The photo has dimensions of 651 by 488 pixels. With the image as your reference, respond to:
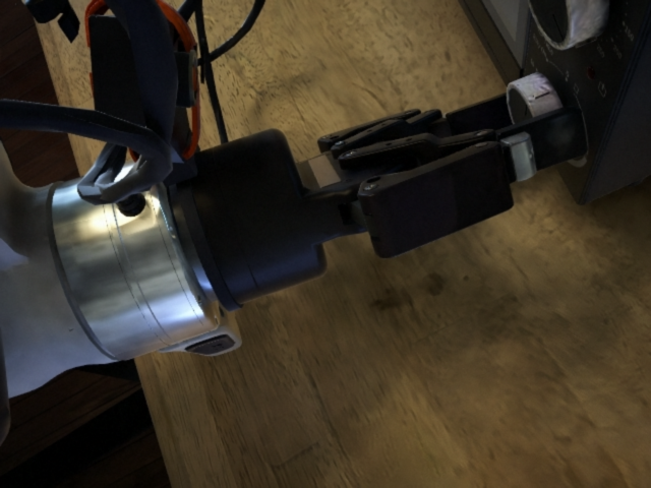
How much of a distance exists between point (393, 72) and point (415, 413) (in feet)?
0.71

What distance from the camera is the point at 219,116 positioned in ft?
1.37

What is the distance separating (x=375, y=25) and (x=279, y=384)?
24.7 cm

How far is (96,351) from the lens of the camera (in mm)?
276

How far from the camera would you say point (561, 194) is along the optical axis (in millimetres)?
366

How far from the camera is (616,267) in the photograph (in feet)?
1.13

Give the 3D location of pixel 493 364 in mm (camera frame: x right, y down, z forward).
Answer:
(91, 65, 350)

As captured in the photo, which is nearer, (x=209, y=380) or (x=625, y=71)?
(x=625, y=71)

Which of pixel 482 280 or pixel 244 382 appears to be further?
pixel 244 382

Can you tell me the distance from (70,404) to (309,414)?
51.54 inches

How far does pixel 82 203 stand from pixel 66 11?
84mm

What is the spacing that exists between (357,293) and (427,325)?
47 mm

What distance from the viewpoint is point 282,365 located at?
0.39 meters

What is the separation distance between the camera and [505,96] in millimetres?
335

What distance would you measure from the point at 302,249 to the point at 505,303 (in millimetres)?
139

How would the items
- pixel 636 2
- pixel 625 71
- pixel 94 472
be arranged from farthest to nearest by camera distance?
pixel 94 472 > pixel 625 71 > pixel 636 2

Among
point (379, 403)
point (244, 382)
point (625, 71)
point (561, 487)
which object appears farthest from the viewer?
point (244, 382)

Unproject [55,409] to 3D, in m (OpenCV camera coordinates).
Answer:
(-0.634, 0.388, 1.524)

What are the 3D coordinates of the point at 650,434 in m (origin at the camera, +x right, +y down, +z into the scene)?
(0.158, 0.093, 0.316)

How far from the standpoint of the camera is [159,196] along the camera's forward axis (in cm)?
26.6

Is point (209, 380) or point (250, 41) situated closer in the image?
point (209, 380)

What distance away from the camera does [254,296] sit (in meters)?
0.29

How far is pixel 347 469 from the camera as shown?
359mm
